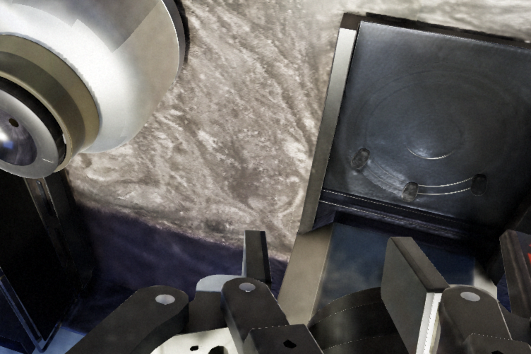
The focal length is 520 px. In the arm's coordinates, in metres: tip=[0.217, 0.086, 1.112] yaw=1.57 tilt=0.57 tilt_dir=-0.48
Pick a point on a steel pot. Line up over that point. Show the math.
Steel pot: pixel (104, 22)
Going straight down, the gripper lands: above the image
Error right in the image: about -0.198 m
Error up in the image: about -0.068 m
Image right, in the arm's axes = (cos(yaw), sin(yaw)) = (cos(1.57), sin(1.57)) = (0.001, 1.000)
Image up, in the arm's axes = (-sin(yaw), cos(yaw)) = (-1.000, 0.001)
Move = error right * image right + error up * image up = -0.198 * (0.001, 1.000) + (-0.068) * (-1.000, 0.001) = (0.068, -0.198) m
Goal = tip + move = (0.217, 0.086) + (0.068, -0.198) = (0.285, -0.112) m
Length of the move = sqrt(0.068^2 + (-0.198)^2) = 0.209 m
Lined up already (within 0.02 m)? 0.209 >= 0.02, so no
